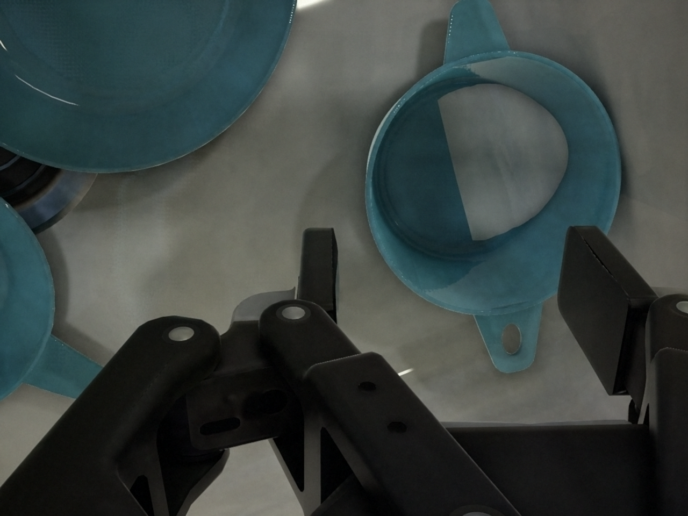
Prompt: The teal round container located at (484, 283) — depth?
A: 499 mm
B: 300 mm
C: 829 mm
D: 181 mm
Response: B

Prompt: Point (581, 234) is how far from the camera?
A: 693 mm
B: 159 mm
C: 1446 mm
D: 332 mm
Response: B

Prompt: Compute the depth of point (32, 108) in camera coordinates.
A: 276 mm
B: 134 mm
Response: A

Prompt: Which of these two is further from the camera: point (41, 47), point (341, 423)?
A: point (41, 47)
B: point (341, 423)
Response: A

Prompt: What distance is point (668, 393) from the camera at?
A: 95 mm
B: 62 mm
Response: A

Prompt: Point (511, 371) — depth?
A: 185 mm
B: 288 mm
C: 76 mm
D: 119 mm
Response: B

